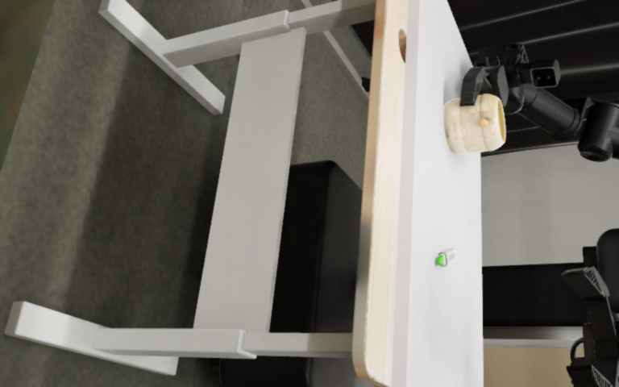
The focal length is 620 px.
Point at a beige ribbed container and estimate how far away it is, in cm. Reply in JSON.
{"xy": [488, 135], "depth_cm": 111.5}
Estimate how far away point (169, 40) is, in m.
1.414
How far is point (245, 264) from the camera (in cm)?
110.1
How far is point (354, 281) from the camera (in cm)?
157.0
